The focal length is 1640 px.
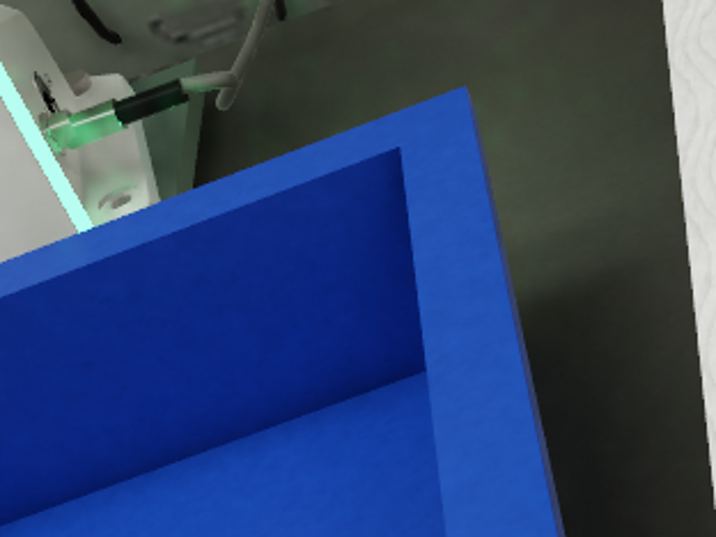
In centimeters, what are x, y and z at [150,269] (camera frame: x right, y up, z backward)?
(-5.9, 0.0, -48.4)

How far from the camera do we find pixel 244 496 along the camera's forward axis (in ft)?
1.614

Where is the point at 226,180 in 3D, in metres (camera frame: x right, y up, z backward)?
(-0.038, 0.026, -0.492)

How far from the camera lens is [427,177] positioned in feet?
1.458

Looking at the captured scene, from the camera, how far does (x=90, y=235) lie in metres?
0.497

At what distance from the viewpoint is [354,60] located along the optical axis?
0.726 m

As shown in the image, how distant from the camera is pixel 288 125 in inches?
27.55

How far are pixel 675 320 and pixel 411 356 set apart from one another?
0.081 m

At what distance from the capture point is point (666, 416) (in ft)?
1.476

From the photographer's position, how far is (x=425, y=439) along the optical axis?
0.479 metres

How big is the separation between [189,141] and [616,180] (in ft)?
0.661

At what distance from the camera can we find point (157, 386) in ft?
1.660

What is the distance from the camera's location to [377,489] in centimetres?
46.9

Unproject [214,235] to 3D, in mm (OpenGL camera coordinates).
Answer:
(-41, 9, -479)
